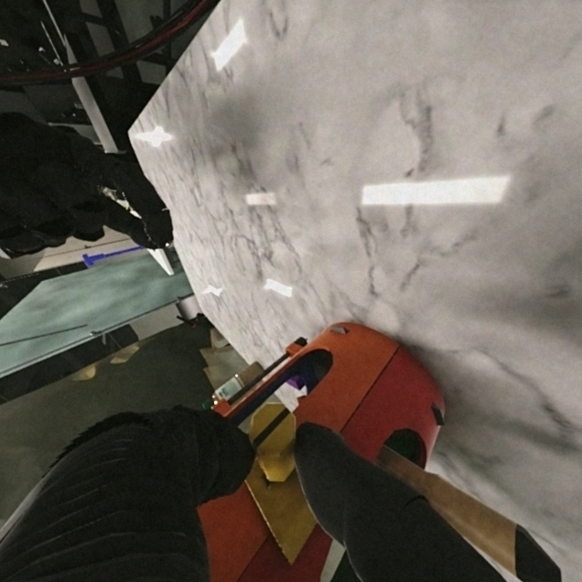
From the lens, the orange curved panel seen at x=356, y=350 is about 16.4 cm away.
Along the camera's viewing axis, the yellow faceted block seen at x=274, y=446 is 6.1 cm out.
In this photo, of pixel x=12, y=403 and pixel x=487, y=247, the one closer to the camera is pixel x=487, y=247.
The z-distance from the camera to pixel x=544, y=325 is 10.0 cm.
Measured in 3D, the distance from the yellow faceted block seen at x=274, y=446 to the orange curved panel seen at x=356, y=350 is 12.1 cm.
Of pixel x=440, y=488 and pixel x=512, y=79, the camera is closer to pixel x=512, y=79.
